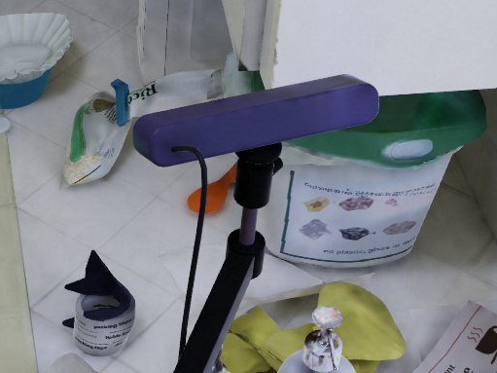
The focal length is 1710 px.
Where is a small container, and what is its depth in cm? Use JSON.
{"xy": [103, 331], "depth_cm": 166.1}
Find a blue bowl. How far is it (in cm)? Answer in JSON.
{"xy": [24, 95], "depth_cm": 195.6}
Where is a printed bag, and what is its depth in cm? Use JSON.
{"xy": [94, 135], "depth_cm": 187.2}
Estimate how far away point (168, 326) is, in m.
1.720
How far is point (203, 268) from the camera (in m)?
1.786
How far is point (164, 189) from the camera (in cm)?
188.3
